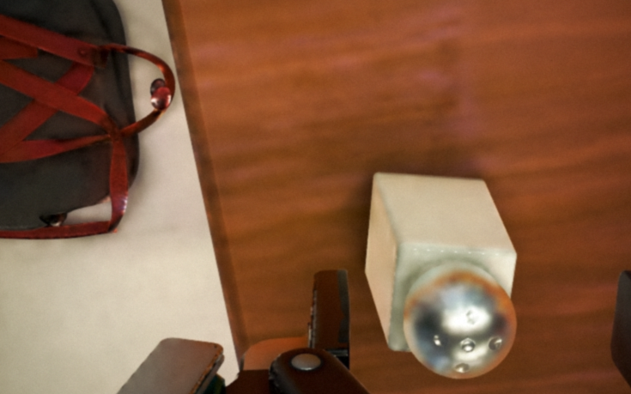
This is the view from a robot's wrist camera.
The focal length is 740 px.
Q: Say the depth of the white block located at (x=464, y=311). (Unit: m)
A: 0.160 metres or so.
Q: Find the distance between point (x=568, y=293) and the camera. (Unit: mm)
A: The camera is 243 millimetres from point (x=568, y=293).
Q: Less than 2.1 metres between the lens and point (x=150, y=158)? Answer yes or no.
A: yes
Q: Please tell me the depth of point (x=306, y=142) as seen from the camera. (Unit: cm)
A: 23.0 centimetres or so.
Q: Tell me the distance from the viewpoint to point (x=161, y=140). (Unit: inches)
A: Its depth is about 39.8 inches.
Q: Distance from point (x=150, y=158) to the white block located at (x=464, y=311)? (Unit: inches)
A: Roughly 35.4 inches in a straight line.
